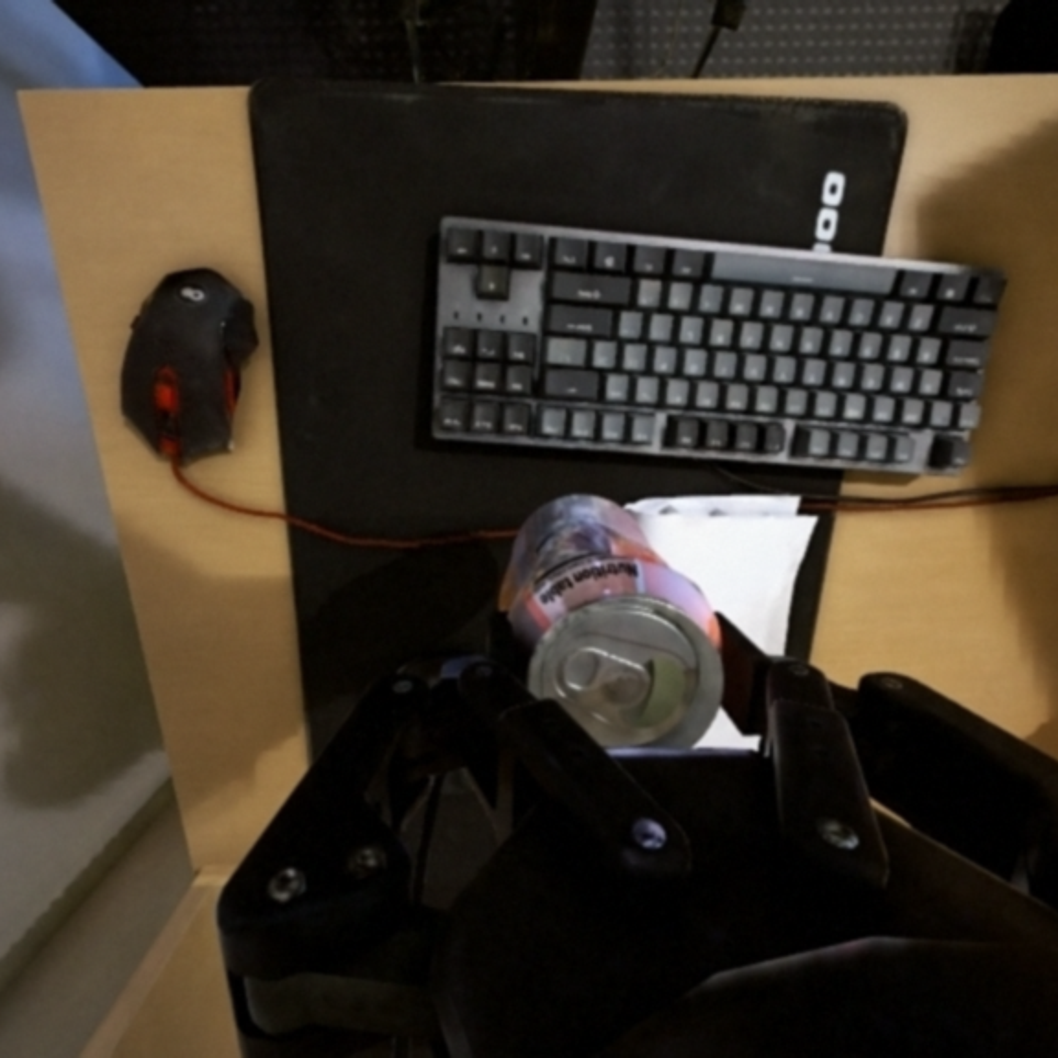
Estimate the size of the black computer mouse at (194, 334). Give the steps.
Physical span ≈ 12.2 cm
Edges: (164, 453), (211, 268)
Span in pixels = √((211 − 164)² + (453 − 268)²) = 191 px
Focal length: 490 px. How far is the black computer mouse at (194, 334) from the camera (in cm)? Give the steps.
Distance from the camera = focal length × physical span ÷ span in pixels = 490 × 12.2 ÷ 191 = 31.3 cm
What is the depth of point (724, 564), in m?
0.35
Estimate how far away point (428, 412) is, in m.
0.34
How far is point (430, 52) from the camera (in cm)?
93.0
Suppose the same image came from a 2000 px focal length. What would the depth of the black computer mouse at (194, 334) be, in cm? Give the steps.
Distance from the camera = focal length × physical span ÷ span in pixels = 2000 × 12.2 ÷ 191 = 127.7 cm
